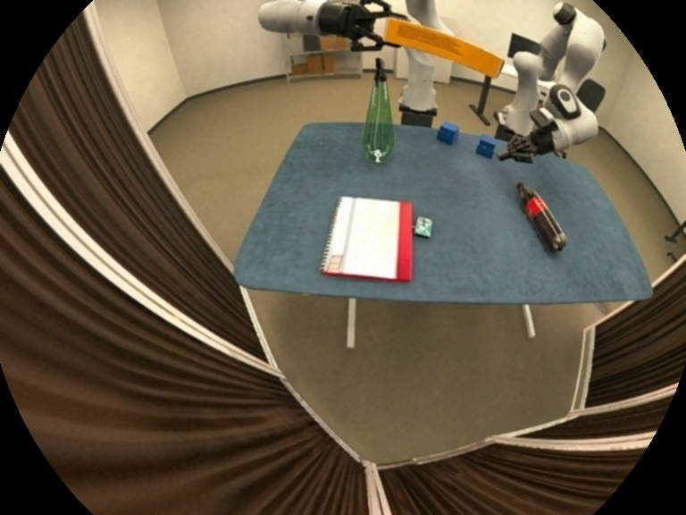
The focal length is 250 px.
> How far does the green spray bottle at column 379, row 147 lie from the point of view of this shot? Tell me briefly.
Somewhere near 65.1 cm.
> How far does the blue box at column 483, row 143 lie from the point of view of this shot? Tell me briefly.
Somewhere near 70.1 cm.
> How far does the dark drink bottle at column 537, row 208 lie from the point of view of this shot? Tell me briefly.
Somewhere near 52.0 cm.
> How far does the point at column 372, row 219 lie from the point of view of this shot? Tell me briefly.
Somewhere near 56.5 cm.
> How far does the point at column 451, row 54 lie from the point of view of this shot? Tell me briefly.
Somewhere near 31.3 cm.
